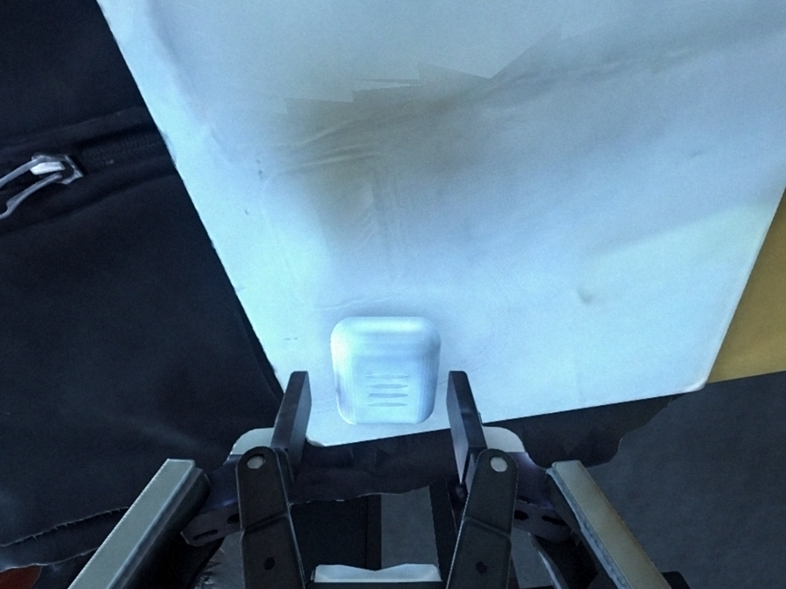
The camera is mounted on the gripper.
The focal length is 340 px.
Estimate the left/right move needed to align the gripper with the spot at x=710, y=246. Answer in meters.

0.126 meters right

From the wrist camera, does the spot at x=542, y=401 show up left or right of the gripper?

right

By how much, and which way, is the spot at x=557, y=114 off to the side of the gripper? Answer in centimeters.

5.5 centimeters right

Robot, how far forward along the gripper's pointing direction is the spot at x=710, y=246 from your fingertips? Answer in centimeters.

about 1.2 centimeters

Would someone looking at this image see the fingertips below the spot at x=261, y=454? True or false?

false

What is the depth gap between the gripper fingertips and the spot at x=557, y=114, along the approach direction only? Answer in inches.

about 0.4 inches

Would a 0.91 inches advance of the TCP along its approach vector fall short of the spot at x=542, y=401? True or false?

false

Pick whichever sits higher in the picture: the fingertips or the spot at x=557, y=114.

the spot at x=557, y=114

